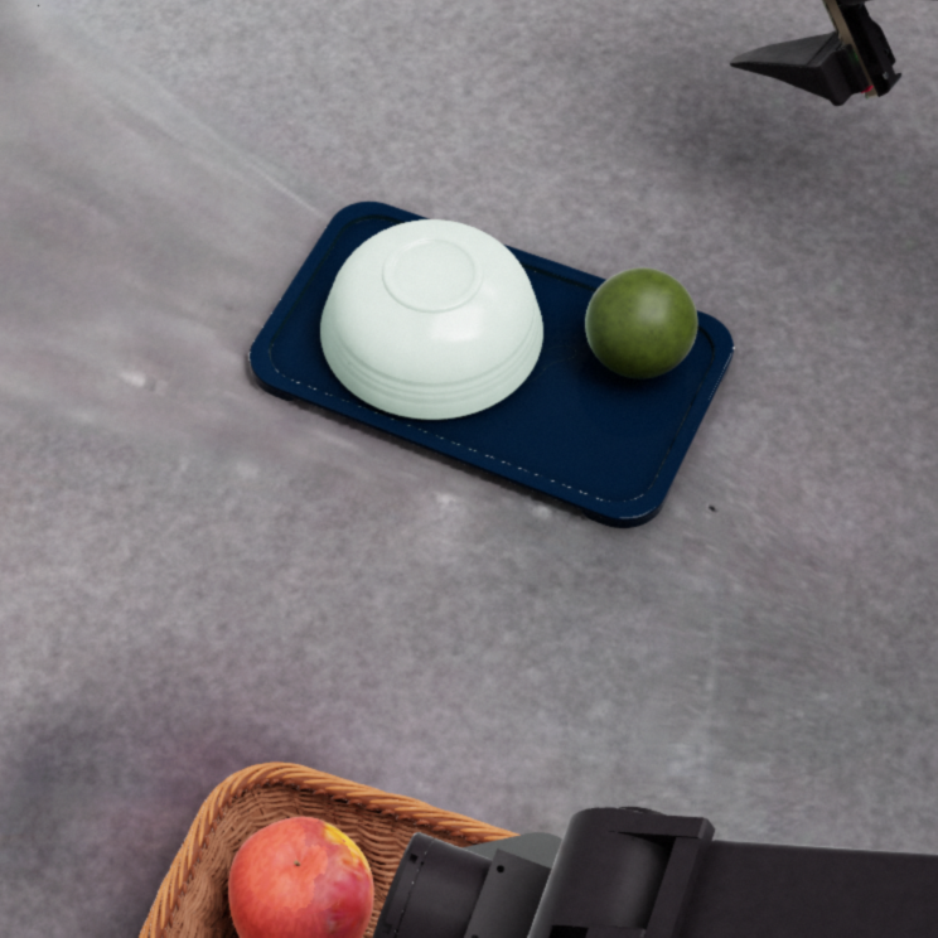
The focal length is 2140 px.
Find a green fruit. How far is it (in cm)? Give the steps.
Pixel: (641, 333)
Endpoints: (601, 362), (680, 283)
Size in pixels = √((680 − 601)² + (362 − 283)²) = 112 px
Physical size ≈ 6.6 cm
Distance from the camera = focal length × physical size ÷ size in pixels = 2140 × 6.6 ÷ 112 = 126.1 cm
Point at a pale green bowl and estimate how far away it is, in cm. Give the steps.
Pixel: (416, 339)
Endpoints: (334, 281), (535, 361)
Size in pixels = √((535 − 334)² + (361 − 281)²) = 216 px
Physical size ≈ 13.1 cm
Distance from the camera = focal length × physical size ÷ size in pixels = 2140 × 13.1 ÷ 216 = 129.8 cm
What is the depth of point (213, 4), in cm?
150.6
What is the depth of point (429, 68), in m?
1.46
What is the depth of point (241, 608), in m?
1.23
